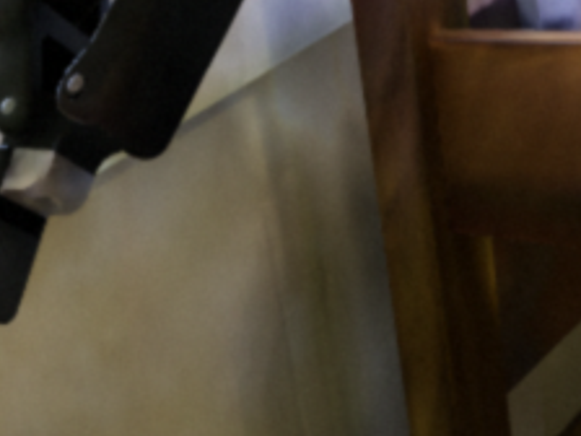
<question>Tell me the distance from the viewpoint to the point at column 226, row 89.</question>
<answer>Roughly 872 mm</answer>
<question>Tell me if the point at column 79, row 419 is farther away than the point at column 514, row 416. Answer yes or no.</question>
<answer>No</answer>
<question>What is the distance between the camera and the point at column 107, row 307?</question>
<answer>Roughly 824 mm</answer>
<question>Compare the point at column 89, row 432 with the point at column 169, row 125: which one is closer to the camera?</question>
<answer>The point at column 169, row 125</answer>
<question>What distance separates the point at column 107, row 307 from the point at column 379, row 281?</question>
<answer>Roughly 314 mm</answer>
